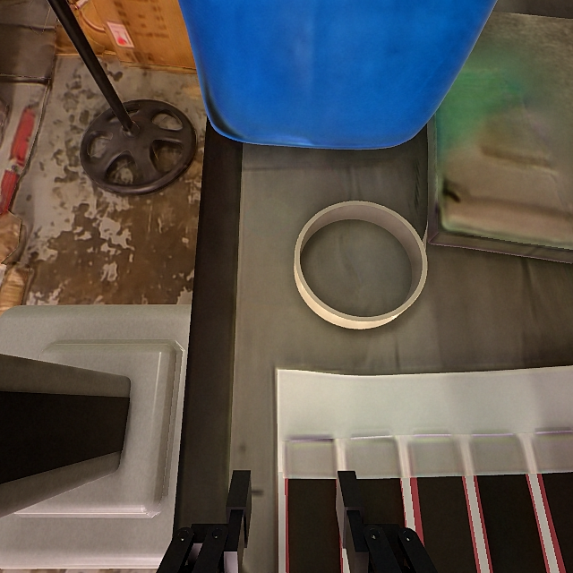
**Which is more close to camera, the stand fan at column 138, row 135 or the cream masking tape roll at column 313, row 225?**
The cream masking tape roll

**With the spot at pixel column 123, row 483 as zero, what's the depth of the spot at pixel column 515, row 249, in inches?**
-14.5 inches

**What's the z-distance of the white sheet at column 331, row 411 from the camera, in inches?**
7.8 inches

